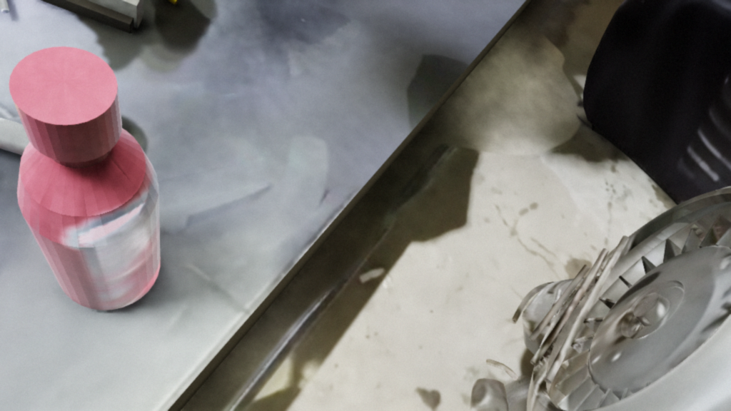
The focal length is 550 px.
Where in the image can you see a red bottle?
(82, 205)

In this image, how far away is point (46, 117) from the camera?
20.9cm

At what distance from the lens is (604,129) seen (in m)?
0.857

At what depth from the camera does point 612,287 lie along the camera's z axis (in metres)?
0.425

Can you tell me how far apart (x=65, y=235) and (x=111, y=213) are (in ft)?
0.088

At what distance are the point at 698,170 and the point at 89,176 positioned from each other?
2.706 feet

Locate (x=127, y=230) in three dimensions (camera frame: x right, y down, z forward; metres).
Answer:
(-0.124, 0.013, 0.285)

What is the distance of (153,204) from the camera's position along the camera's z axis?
0.297 m

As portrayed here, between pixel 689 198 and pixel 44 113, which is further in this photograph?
pixel 689 198

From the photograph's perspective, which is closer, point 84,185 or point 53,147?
point 53,147

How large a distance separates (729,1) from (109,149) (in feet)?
2.206

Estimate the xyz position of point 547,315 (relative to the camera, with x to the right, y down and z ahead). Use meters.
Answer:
(0.128, 0.077, 0.384)

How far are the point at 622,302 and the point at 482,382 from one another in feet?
0.456

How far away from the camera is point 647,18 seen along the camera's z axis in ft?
2.210

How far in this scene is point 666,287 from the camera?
32.5 centimetres

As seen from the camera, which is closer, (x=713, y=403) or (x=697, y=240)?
(x=713, y=403)

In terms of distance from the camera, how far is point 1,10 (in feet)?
1.473

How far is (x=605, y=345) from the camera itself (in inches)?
13.05
